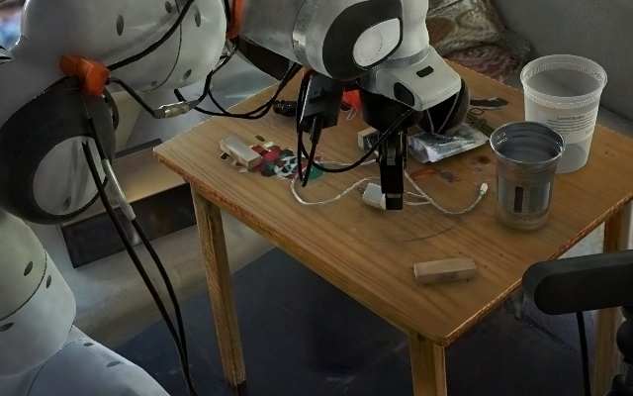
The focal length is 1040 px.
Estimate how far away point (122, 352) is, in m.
2.020
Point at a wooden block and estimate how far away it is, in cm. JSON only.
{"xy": [239, 151], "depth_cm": 156.7}
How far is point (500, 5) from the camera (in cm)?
277.0
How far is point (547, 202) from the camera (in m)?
1.371
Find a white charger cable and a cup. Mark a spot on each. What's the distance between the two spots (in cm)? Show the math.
White charger cable: pixel (482, 191), depth ≈ 145.8 cm
Cup: pixel (522, 194), depth ≈ 135.0 cm
Difference in the image plane ≈ 3.6 cm
Depth difference = 145.8 − 135.0 = 10.8 cm
Total distance = √(difference in the image plane² + depth difference²) = √(3.6² + 10.8²) = 11.4 cm
